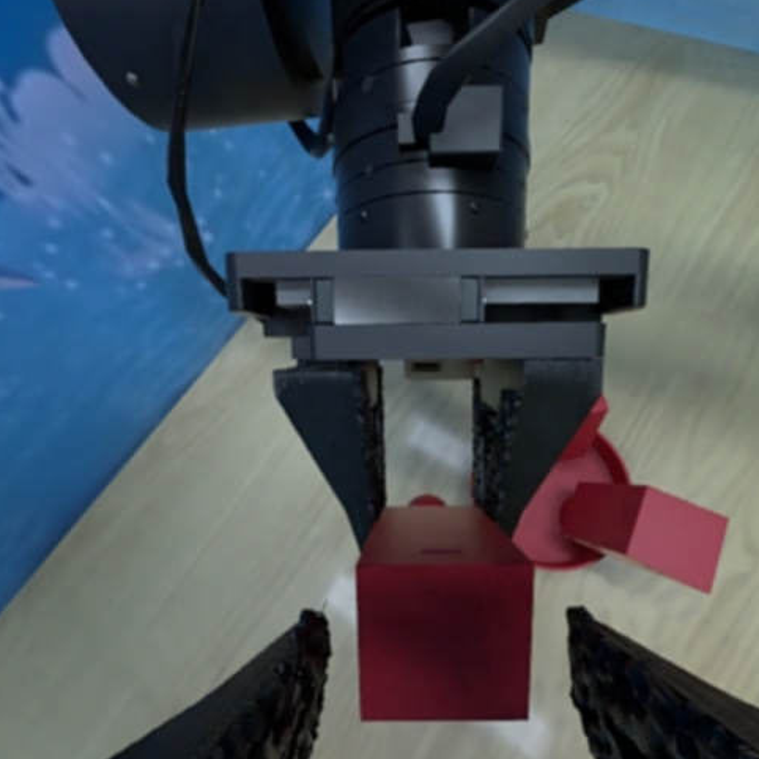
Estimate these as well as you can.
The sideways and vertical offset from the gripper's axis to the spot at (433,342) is 3 mm to the left and 68 mm up.
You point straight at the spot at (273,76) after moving 48 mm to the left and 144 mm up.
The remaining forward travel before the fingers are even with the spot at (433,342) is 9 mm.
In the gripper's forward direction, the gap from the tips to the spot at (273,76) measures 43 mm.
